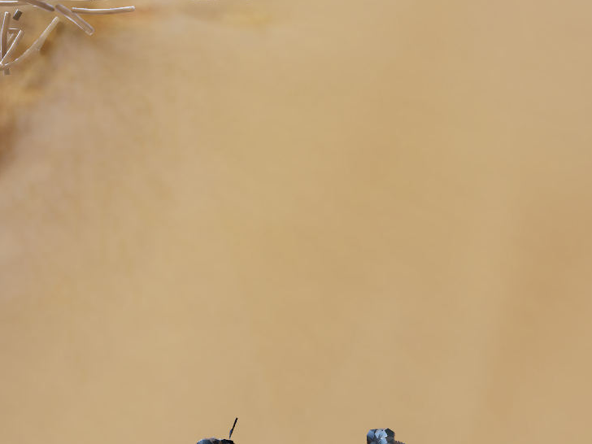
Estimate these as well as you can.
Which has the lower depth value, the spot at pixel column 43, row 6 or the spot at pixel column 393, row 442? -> spot at pixel column 393, row 442
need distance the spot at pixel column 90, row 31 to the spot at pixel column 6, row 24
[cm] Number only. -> 3.0
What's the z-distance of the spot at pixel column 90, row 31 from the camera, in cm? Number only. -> 30.3
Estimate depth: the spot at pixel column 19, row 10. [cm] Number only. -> 30.1
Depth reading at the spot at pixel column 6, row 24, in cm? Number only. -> 29.5
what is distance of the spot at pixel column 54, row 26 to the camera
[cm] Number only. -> 31.2
